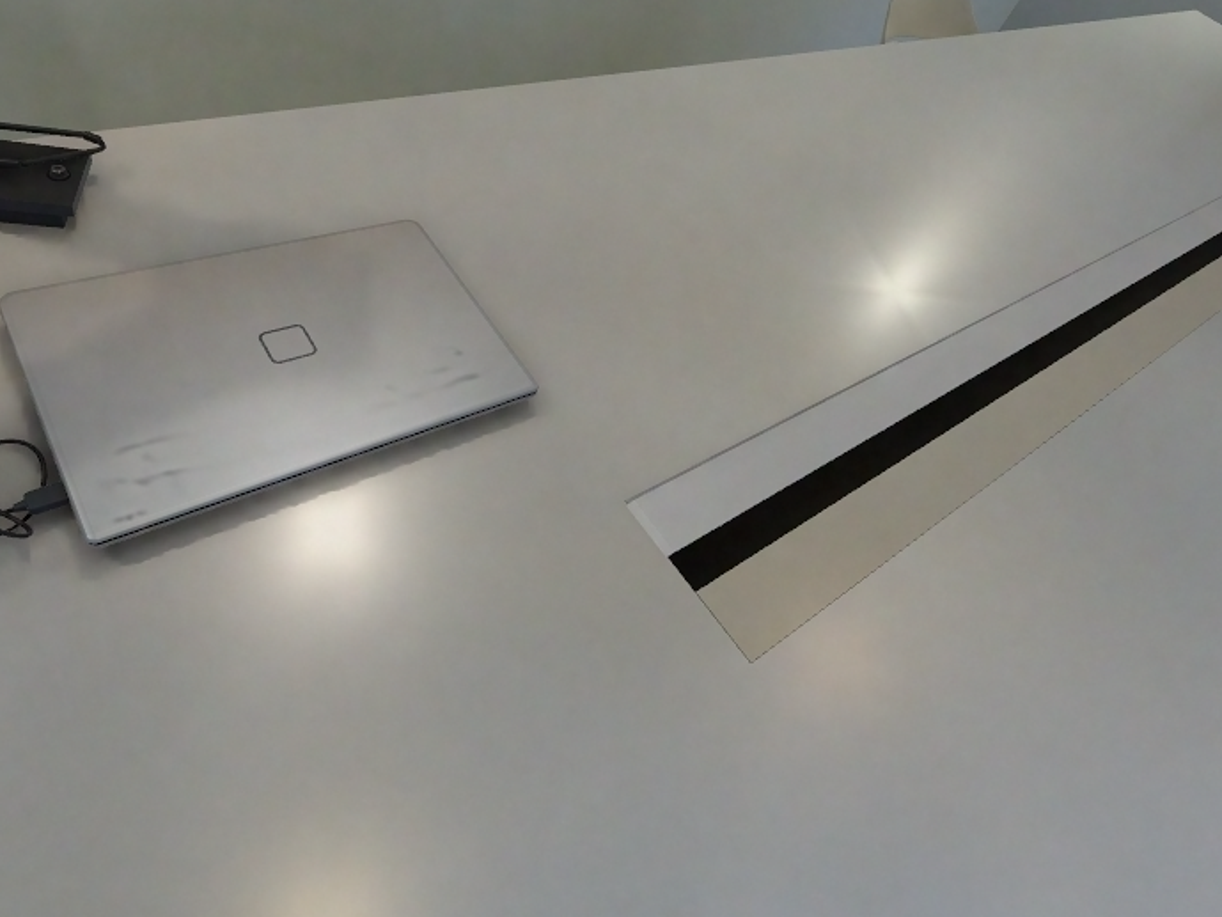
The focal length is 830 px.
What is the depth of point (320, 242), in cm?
70.5
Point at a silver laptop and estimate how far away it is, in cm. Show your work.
Position in the image: (346, 332)
Edges: (40, 425), (460, 278)
Span in the image = sqrt((460 - 40)^2 + (425 - 278)^2) = 445 px
Actual span: about 32.5 cm
Depth = focal length * actual span / span in the image = 830 * 32.5 / 445 = 60.6 cm
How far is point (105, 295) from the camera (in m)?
0.60
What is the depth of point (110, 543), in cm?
49.7
